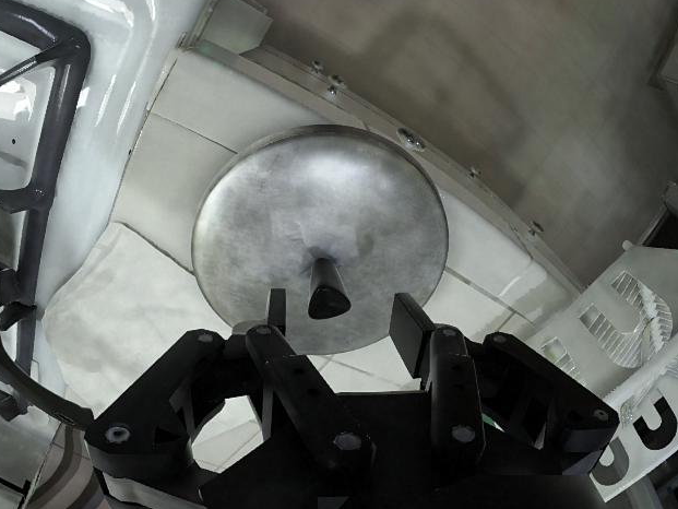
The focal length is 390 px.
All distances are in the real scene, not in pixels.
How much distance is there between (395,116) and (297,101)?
98.1 cm

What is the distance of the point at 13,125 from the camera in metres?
0.194

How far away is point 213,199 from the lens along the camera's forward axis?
0.194 metres

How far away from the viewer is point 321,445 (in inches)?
2.76

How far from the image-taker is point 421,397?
0.328 feet

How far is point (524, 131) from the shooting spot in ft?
3.846

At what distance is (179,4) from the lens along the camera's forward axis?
0.155 metres

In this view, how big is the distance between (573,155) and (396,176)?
138.3 cm

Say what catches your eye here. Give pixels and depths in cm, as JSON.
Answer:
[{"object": "burner grate", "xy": [36, 203], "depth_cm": 19.4}]

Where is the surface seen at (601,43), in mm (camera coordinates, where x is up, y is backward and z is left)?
(717, -1022, -970)

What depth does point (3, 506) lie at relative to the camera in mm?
245

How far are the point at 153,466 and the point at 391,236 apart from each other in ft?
0.567

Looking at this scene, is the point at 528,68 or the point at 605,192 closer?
the point at 528,68

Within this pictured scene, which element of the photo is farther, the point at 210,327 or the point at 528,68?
the point at 528,68

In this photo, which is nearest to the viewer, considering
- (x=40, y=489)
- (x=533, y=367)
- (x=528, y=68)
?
(x=533, y=367)

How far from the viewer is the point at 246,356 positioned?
0.374ft

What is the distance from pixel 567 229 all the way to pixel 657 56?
842 mm

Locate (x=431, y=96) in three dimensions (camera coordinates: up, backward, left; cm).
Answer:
(46.7, -108.4, -29.4)
